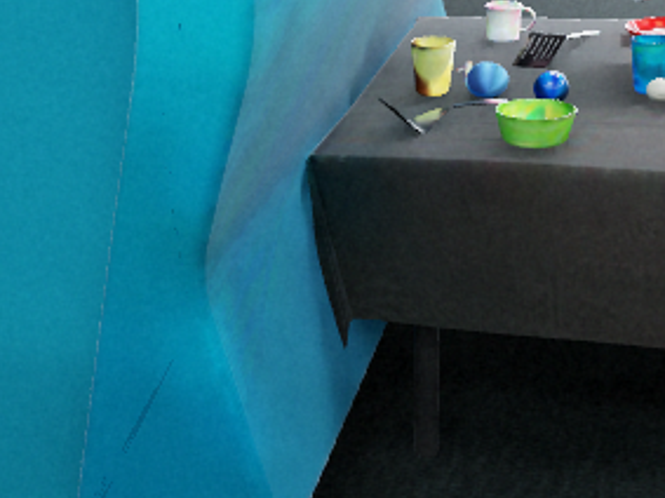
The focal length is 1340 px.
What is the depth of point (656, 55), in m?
2.189
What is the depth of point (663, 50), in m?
2.185
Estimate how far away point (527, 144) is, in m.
1.970
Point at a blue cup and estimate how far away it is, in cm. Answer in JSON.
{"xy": [654, 52], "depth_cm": 218.8}
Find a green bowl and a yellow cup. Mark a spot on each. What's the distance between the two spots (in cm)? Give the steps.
Green bowl: at (525, 116), depth ~ 205.4 cm
Yellow cup: at (431, 50), depth ~ 225.5 cm
Offset across the image ~ 16.5 cm
Depth offset = 225.5 - 205.4 = 20.1 cm
Total distance = sqrt(offset across the image**2 + depth offset**2) = sqrt(16.5**2 + 20.1**2) = 26.0 cm
